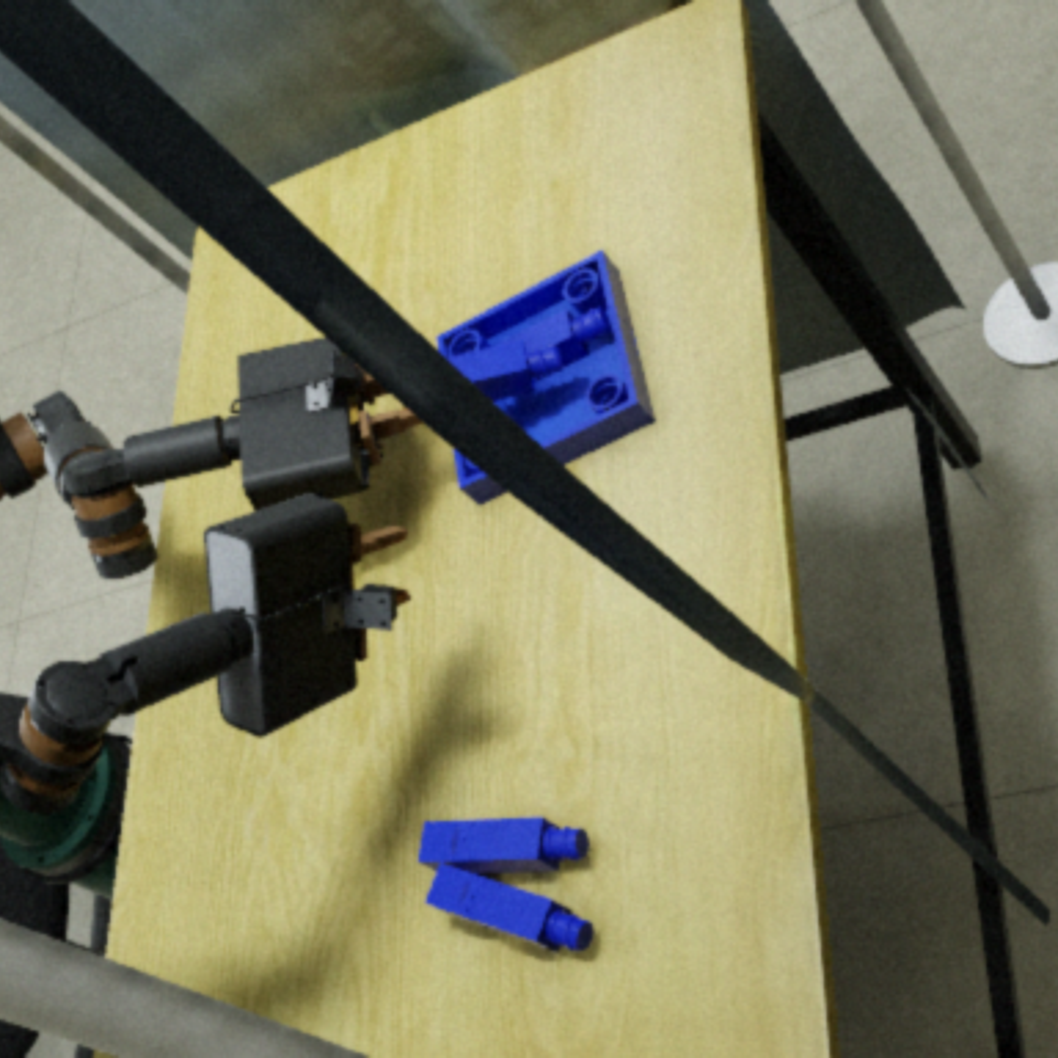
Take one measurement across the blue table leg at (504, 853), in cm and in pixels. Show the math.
True span ≈ 3.9 cm
Opposite edges: (504, 818), (504, 873)
Span in the image = 873 - 818 = 55 px
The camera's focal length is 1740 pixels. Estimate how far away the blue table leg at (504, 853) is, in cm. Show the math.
Distance from the camera = focal length · true span / span in the image = 1740 · 3.9 / 55 = 123.4 cm
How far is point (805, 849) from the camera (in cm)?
110.0
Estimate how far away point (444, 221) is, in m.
1.559
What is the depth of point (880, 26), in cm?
164.3
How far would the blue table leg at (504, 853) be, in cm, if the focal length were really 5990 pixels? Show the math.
Distance from the camera = focal length · true span / span in the image = 5990 · 3.9 / 55 = 424.7 cm
